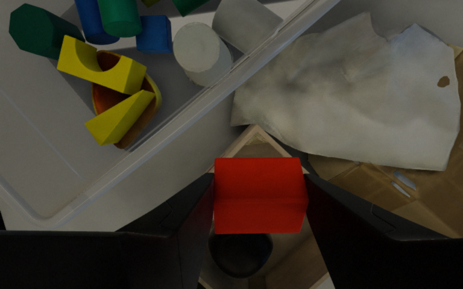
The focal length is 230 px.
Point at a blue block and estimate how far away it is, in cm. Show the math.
Position in the image: (148, 40)
Edges: (135, 35), (171, 33)
Span in pixels = √((171 - 135)² + (35 - 33)²) = 36 px
Physical span ≈ 3.3 cm
Distance = focal length · physical span / span in pixels = 230 · 3.3 / 36 = 21.1 cm
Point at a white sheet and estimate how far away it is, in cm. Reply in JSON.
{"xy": [298, 100], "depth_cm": 18.4}
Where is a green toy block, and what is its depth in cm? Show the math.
Position in the image: (30, 21)
Edges: (38, 55), (52, 13)
Span in pixels = √((52 - 38)² + (55 - 13)²) = 44 px
Physical span ≈ 3.8 cm
Distance = focal length · physical span / span in pixels = 230 · 3.8 / 44 = 19.9 cm
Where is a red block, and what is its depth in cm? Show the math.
Position in the image: (258, 203)
Edges: (213, 196), (308, 194)
Span in pixels = √((308 - 213)² + (196 - 194)²) = 95 px
Physical span ≈ 4.0 cm
Distance = focal length · physical span / span in pixels = 230 · 4.0 / 95 = 9.7 cm
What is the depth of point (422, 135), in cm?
17.4
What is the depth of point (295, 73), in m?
0.181
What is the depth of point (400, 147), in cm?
17.6
